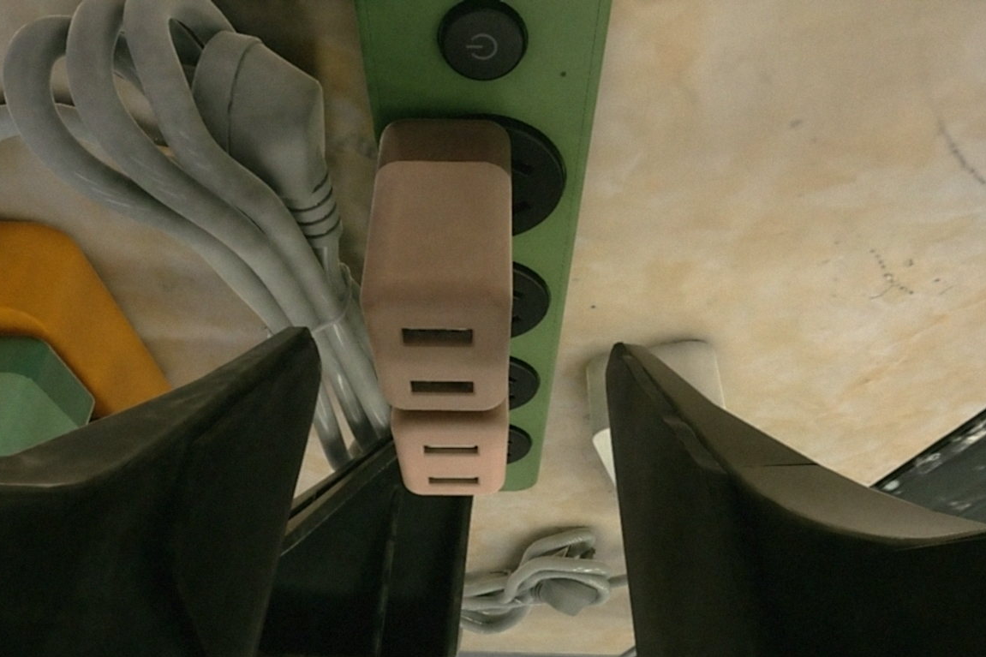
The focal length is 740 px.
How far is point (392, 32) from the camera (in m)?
0.135
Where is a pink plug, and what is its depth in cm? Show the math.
Pixel: (431, 359)
Opposite edges: (434, 409), (439, 119)
Apparent span = √((439 - 434)² + (409 - 119)²) = 290 px
Real span ≈ 5.8 cm
Distance from the camera = focal length · real span / apparent span = 740 · 5.8 / 290 = 14.8 cm
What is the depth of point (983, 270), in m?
0.241
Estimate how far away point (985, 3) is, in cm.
16.3
